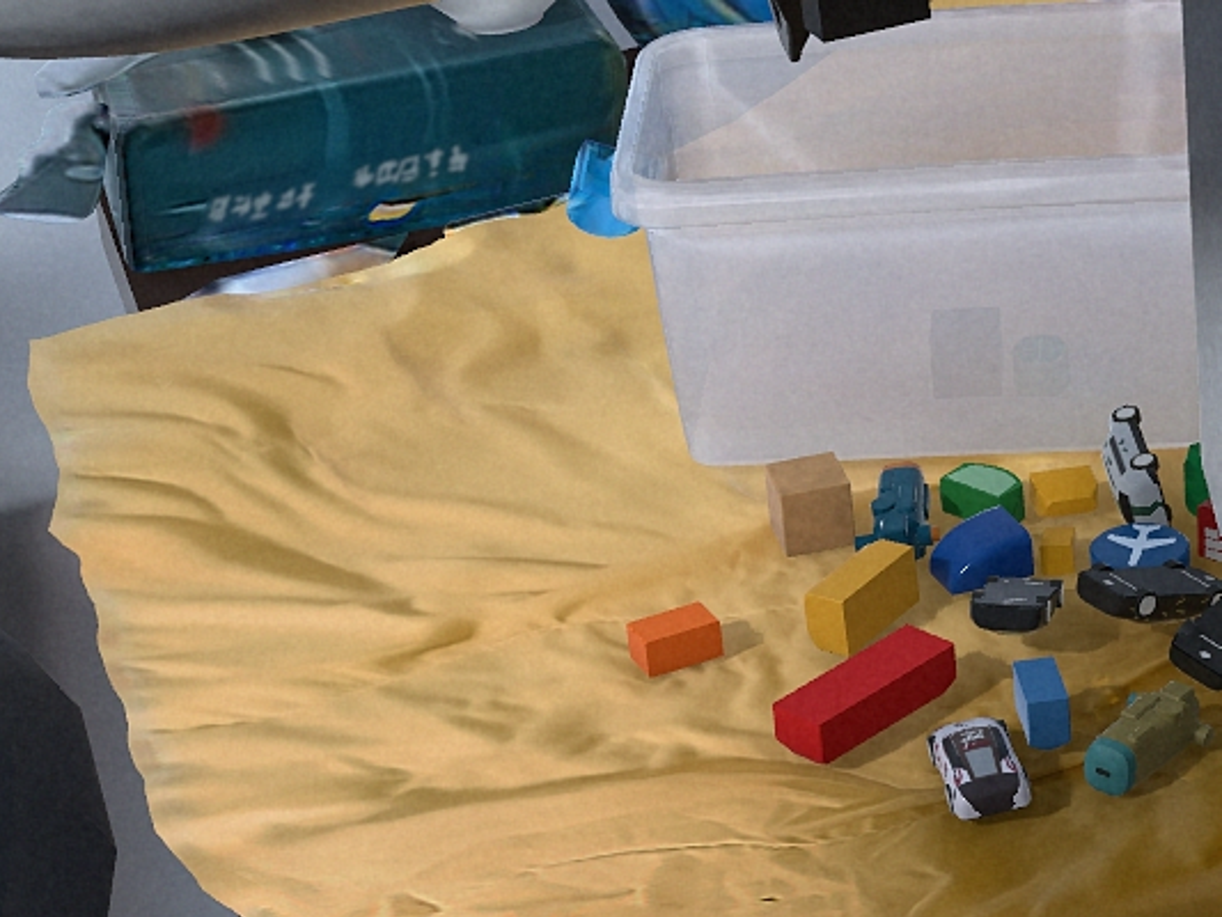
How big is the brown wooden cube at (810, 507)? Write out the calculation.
Actual size ~ 4.0 cm
Edges: (801, 456), (818, 549)
Apparent size = sqrt((818 - 801)**2 + (549 - 456)**2) = 95 px
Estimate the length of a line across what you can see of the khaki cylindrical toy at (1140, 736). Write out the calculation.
Actual size ~ 2.5 cm
Edges: (1125, 708), (1158, 767)
Apparent size = sqrt((1158 - 1125)**2 + (767 - 708)**2) = 68 px
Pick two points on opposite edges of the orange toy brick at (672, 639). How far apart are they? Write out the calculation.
Actual size ~ 3.7 cm
Edges: (630, 653), (719, 625)
Apparent size = sqrt((719 - 630)**2 + (653 - 625)**2) = 93 px
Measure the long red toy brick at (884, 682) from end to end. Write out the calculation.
Actual size ~ 8.1 cm
Edges: (782, 744), (953, 642)
Apparent size = sqrt((953 - 782)**2 + (744 - 642)**2) = 199 px
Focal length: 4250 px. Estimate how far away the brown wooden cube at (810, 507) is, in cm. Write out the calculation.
Distance from the camera = focal length * actual size / apparent size = 4250 * 4.0 / 95 = 178.9 cm
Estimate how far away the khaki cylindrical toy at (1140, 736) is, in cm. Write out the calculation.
Distance from the camera = focal length * actual size / apparent size = 4250 * 2.5 / 68 = 156.2 cm
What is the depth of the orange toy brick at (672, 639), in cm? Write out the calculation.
Distance from the camera = focal length * actual size / apparent size = 4250 * 3.7 / 93 = 169.1 cm
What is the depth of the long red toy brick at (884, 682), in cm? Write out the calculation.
Distance from the camera = focal length * actual size / apparent size = 4250 * 8.1 / 199 = 173.0 cm
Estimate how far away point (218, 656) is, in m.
1.75
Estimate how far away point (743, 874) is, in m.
1.56
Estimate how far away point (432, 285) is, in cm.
199.0
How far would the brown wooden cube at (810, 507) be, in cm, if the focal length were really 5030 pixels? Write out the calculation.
Distance from the camera = focal length * actual size / apparent size = 5030 * 4.0 / 95 = 211.8 cm
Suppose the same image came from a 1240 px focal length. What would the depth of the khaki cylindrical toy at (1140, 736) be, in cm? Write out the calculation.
Distance from the camera = focal length * actual size / apparent size = 1240 * 2.5 / 68 = 45.6 cm
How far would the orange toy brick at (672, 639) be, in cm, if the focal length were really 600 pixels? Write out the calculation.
Distance from the camera = focal length * actual size / apparent size = 600 * 3.7 / 93 = 23.9 cm
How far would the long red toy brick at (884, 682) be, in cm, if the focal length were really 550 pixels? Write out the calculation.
Distance from the camera = focal length * actual size / apparent size = 550 * 8.1 / 199 = 22.4 cm
